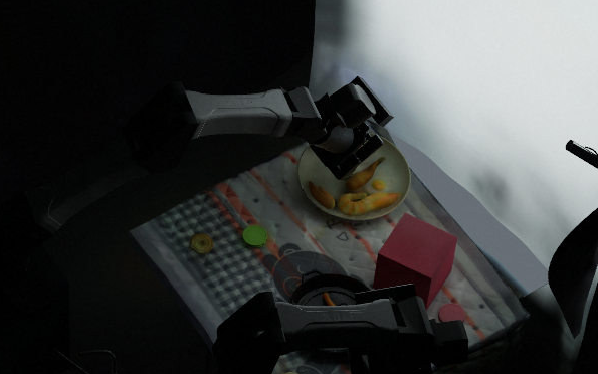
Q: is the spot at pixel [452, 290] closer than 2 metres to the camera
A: No.
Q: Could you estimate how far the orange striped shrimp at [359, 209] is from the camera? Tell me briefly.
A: Around 4.18 metres.
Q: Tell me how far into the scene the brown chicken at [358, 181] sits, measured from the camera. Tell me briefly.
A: The camera is 4.21 metres from the brown chicken at [358, 181].
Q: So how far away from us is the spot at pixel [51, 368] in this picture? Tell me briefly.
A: It's roughly 4.25 metres from the lens.
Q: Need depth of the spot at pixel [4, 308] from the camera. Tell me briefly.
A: Depth: 4.03 metres.
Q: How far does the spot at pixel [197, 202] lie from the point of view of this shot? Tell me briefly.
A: It's about 4.19 metres away.
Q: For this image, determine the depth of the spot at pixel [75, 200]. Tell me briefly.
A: Its depth is about 3.94 metres.
